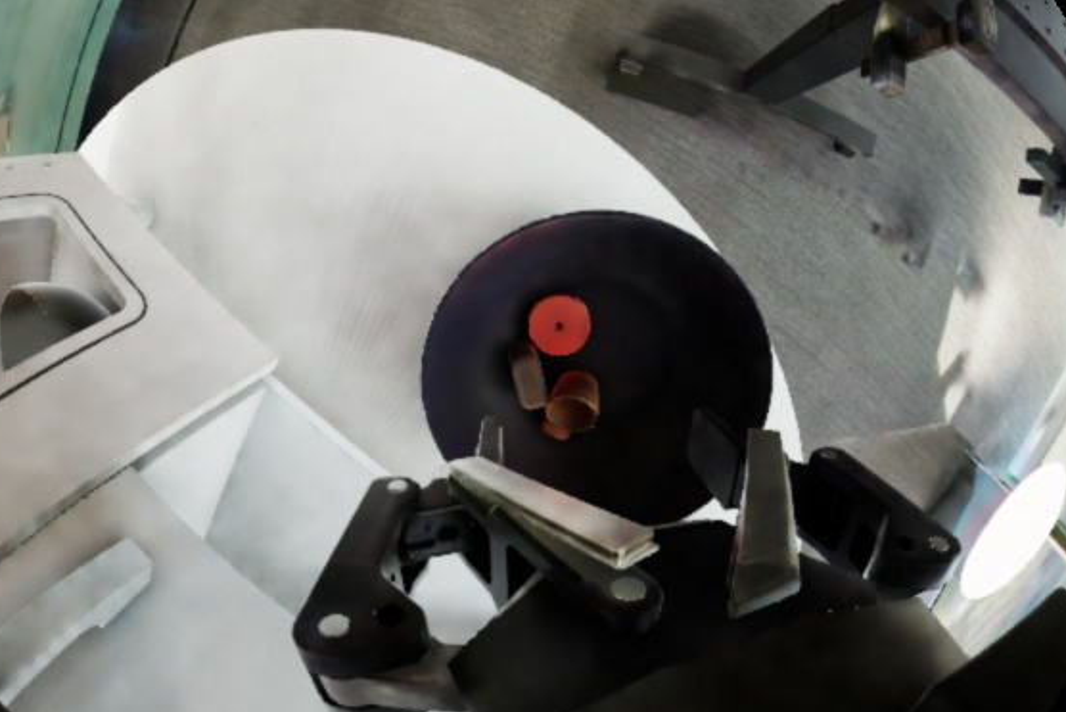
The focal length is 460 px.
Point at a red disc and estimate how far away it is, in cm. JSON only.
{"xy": [556, 306], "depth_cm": 24.6}
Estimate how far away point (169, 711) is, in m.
0.079
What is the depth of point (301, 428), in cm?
23.3
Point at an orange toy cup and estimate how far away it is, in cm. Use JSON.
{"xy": [566, 403], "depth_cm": 26.9}
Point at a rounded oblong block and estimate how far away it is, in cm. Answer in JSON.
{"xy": [526, 388], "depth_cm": 25.0}
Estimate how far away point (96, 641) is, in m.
0.079
